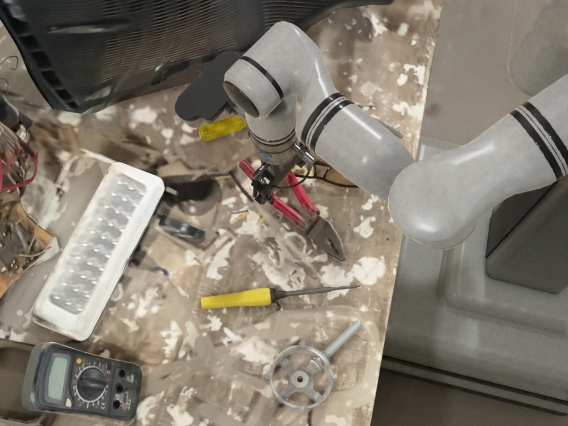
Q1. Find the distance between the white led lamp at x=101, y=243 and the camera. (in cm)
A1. 101.4

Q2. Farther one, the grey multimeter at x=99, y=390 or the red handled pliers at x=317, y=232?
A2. red handled pliers

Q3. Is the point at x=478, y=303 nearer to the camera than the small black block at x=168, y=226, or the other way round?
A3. small black block at x=168, y=226

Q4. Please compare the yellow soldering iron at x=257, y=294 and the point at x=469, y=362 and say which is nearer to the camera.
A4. yellow soldering iron at x=257, y=294

